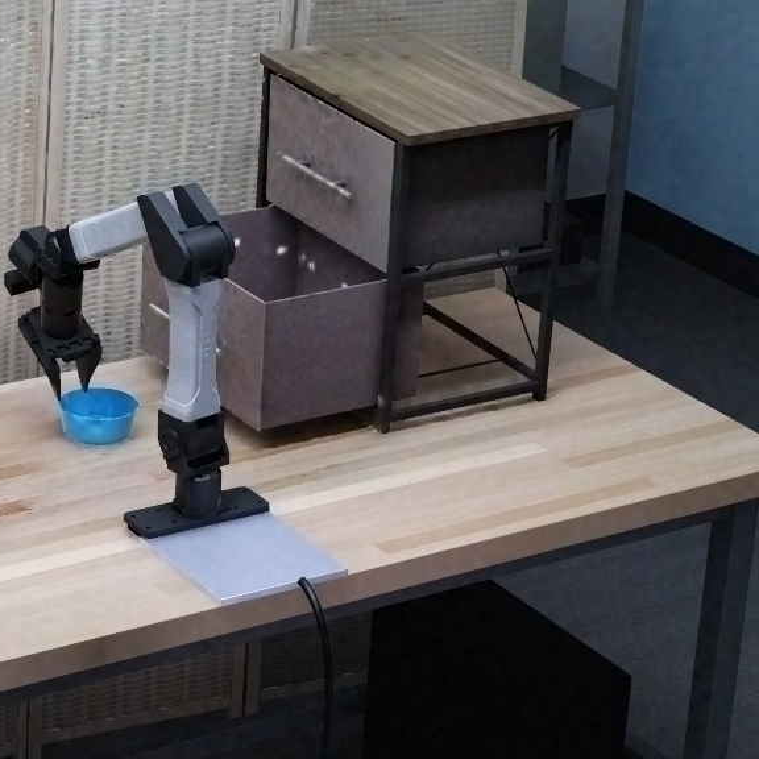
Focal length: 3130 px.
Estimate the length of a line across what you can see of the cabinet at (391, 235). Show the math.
Real size ≈ 62.9 cm
Edges: (368, 422), (417, 30)
Apparent size = √((417 - 368)² + (422 - 30)²) = 395 px
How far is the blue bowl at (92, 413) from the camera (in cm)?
454.5
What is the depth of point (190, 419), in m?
4.198
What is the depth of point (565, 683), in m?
4.633
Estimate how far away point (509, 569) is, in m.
4.398
